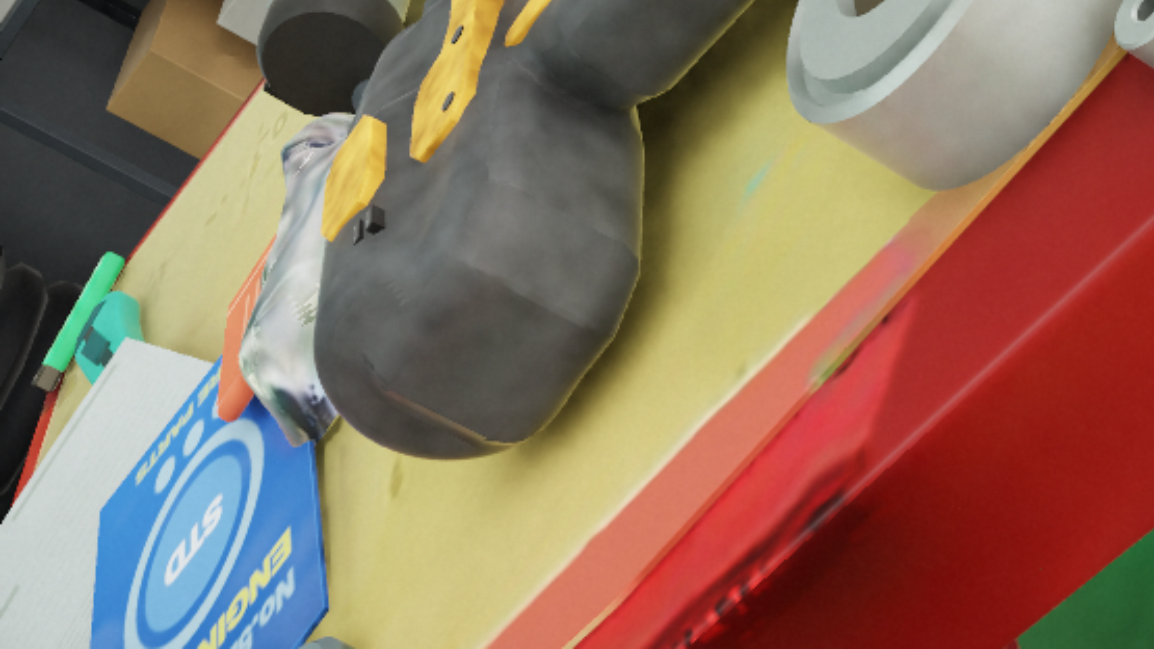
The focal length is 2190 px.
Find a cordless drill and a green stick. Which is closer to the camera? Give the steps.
Cordless drill: at (460, 229), depth ≈ 49.8 cm
Green stick: at (48, 369), depth ≈ 109.7 cm
Comparison: 49.8 < 109.7
Closer to the camera: cordless drill
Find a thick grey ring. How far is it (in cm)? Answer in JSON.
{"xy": [984, 57], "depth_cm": 39.6}
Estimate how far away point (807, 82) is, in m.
0.438
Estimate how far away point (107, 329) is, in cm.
99.9
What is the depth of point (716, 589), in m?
0.429
